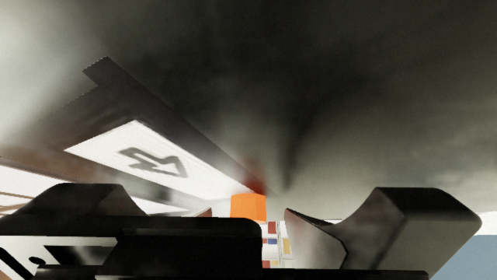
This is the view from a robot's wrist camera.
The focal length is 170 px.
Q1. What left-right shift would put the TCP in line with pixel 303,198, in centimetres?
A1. In the left-right direction, pixel 303,198 is displaced from the claw by 5.0 centimetres right.

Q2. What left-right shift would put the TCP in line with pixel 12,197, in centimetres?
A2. In the left-right direction, pixel 12,197 is displaced from the claw by 22.4 centimetres left.

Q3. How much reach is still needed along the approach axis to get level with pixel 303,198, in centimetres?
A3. The along-axis distance from the fingertips to pixel 303,198 works out to 0.9 centimetres.

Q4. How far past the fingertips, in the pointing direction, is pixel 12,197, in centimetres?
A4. The remaining forward travel before the fingers are even with pixel 12,197 is 1.2 centimetres.

